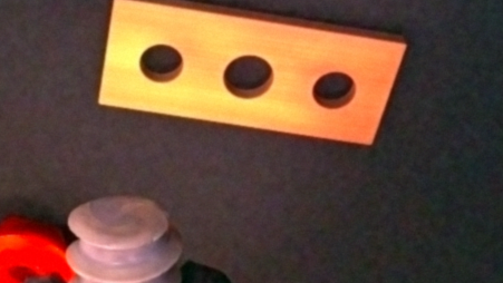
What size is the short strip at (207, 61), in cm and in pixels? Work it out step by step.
Physical span: about 7.0 cm
Opposite edges: (107, 46), (391, 89)
Span in the image = sqrt((391 - 107)^2 + (89 - 46)^2) = 287 px
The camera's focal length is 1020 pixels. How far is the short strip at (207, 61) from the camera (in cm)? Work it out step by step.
Depth = focal length * physical span / span in the image = 1020 * 7.0 / 287 = 24.9 cm
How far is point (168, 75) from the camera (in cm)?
25.4
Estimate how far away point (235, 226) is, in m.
0.28
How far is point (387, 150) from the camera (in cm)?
26.9
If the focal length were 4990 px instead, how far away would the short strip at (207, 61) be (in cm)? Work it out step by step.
Depth = focal length * physical span / span in the image = 4990 * 7.0 / 287 = 121.7 cm
